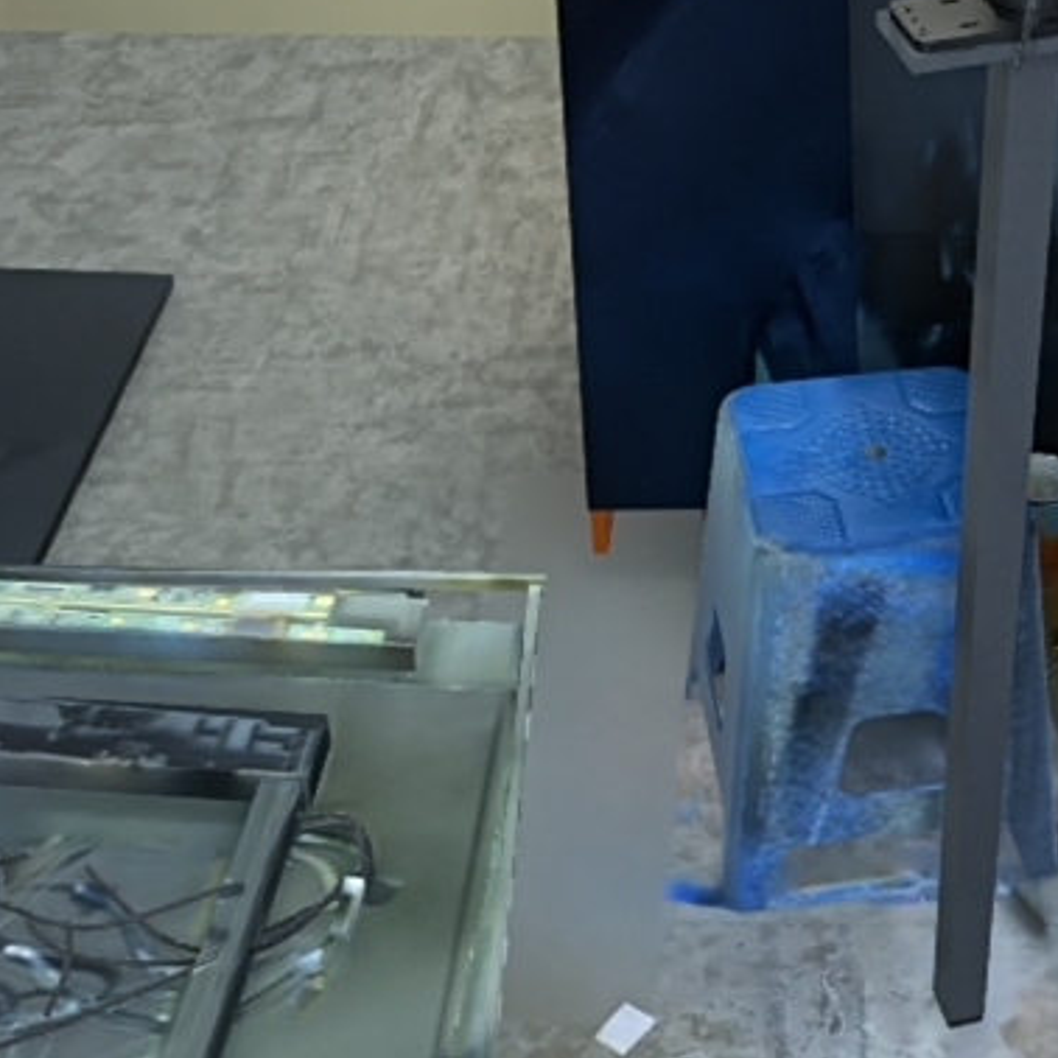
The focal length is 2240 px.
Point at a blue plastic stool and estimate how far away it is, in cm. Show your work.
Position in the image: (841, 530)
Endpoints: (809, 842), (837, 378)
Apparent size = √((837 − 809)² + (842 − 378)²) = 465 px
True size ≈ 49.8 cm
Distance from the camera = focal length × true size / apparent size = 2240 × 49.8 / 465 = 239.9 cm
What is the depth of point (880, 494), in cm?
228.8
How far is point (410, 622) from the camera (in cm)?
158.1
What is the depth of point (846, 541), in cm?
223.3
